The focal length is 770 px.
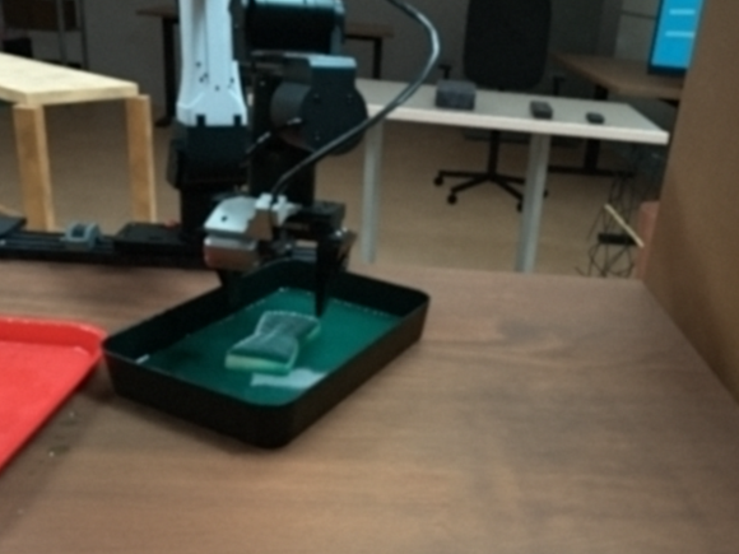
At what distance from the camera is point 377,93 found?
2.451 metres

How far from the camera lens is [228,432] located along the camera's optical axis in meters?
0.601

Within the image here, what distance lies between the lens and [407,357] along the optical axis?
29.25 inches

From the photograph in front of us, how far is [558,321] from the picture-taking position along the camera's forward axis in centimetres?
83.4

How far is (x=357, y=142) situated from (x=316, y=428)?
8.98 inches

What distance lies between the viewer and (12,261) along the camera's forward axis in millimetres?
927

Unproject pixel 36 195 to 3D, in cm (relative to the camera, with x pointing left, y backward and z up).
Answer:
(58.4, -146.1, 14.6)

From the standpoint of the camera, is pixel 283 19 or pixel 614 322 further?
pixel 614 322

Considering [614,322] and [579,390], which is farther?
[614,322]

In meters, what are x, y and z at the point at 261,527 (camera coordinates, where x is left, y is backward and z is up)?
(0.068, -0.514, -0.163)

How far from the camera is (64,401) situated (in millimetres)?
652

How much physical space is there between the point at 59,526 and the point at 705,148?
0.678 meters

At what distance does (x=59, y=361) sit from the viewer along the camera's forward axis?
70.8cm

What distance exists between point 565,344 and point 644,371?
0.086m

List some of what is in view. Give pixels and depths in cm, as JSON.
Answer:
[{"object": "green sponge", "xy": [291, 338], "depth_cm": 70.9}]

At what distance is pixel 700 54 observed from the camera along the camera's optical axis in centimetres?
80.8

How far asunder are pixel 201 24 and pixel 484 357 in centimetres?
44.3

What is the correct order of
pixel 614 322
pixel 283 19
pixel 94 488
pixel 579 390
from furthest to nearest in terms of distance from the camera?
pixel 614 322, pixel 579 390, pixel 283 19, pixel 94 488
